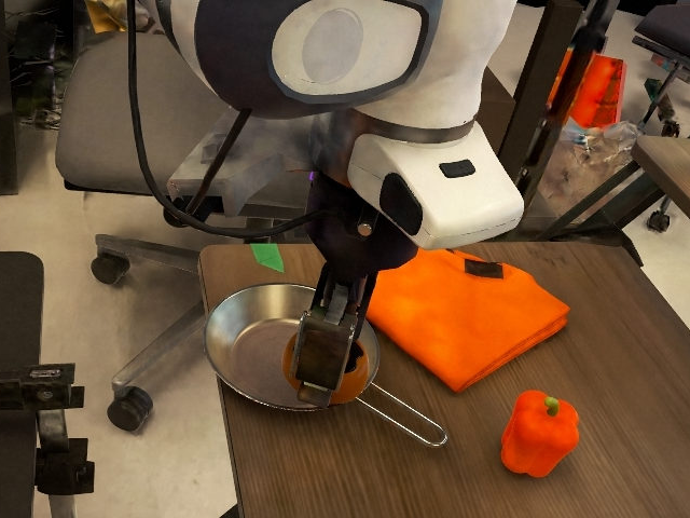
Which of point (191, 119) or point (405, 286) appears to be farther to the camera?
point (191, 119)

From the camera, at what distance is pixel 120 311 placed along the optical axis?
5.142 feet

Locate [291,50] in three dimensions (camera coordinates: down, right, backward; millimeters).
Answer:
(-84, -21, -314)

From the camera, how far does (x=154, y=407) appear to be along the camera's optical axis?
4.595 feet

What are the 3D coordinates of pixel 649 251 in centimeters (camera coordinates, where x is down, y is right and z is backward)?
(-1.9, 83.9, -216.5)

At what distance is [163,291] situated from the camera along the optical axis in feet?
5.36

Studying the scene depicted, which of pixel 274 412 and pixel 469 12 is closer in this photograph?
pixel 469 12

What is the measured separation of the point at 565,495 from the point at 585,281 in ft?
0.88

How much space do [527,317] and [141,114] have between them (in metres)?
0.75

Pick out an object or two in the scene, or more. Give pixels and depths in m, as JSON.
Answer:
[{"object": "orange bell pepper", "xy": [540, 446], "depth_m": 0.540}, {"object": "clamp", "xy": [50, 395], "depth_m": 0.498}]

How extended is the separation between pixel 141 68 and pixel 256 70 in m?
1.07

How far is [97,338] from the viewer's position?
150.1 cm

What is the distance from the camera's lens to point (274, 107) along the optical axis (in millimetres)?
333

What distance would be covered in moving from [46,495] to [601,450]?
0.94 meters

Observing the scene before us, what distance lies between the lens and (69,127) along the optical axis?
1.13 m

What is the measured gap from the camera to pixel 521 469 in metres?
0.56

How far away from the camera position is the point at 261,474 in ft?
1.74

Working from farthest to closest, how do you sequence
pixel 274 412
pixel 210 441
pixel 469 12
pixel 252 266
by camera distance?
pixel 210 441 → pixel 252 266 → pixel 274 412 → pixel 469 12
